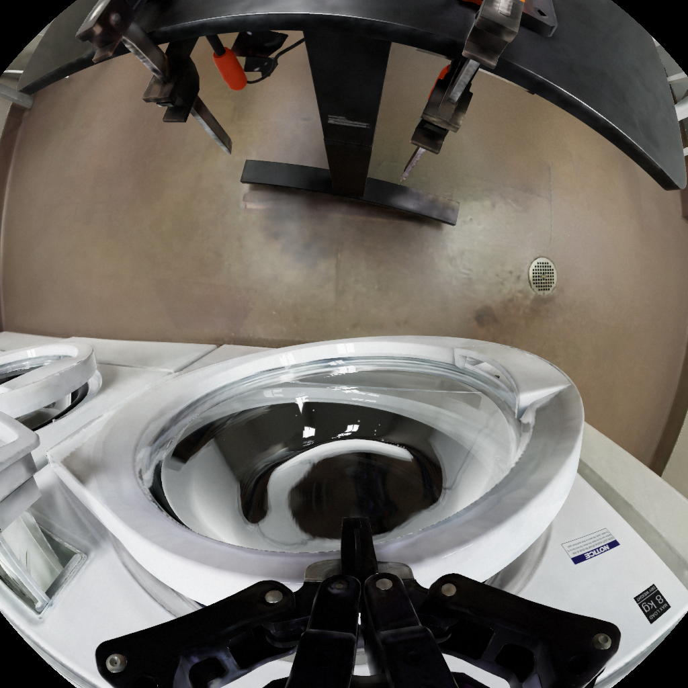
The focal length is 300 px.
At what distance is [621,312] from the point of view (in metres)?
0.86

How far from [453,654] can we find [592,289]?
124.1cm

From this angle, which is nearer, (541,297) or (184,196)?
(184,196)

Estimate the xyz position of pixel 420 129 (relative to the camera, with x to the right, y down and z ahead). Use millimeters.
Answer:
(55, -154, 173)

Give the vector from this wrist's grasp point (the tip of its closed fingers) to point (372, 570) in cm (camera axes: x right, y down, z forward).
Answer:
(0.4, -1.1, -3.5)

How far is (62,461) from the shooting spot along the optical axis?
0.18m

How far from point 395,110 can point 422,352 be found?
0.79 metres

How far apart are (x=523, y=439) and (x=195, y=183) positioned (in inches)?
40.61

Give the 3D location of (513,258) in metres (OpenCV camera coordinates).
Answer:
(0.545, -0.275, 0.832)

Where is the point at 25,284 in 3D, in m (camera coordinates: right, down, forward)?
(-1.538, -0.287, 0.837)

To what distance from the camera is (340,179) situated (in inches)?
24.30

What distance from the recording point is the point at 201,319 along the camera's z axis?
0.88 m

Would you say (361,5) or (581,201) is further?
(581,201)

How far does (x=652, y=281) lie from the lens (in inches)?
32.56

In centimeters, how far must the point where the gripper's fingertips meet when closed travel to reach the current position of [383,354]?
40.2

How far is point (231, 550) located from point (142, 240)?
1.05 metres

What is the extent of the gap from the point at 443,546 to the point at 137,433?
293 millimetres

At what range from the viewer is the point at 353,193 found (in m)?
0.71

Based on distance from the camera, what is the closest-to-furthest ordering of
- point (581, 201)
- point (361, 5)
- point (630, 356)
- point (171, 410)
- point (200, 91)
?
point (361, 5), point (171, 410), point (200, 91), point (581, 201), point (630, 356)

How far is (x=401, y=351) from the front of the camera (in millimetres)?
487

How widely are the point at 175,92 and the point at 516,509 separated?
0.34m

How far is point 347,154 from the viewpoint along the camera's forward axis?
0.46 m

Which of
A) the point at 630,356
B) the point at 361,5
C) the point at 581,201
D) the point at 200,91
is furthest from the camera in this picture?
the point at 630,356

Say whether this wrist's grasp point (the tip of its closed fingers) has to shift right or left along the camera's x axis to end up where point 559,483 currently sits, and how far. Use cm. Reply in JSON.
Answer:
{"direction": "right", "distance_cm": 12.0}

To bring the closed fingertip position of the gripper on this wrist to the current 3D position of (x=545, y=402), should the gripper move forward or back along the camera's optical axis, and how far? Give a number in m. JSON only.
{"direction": "forward", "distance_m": 0.112}

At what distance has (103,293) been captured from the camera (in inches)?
33.72

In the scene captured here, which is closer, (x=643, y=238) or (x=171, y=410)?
(x=171, y=410)
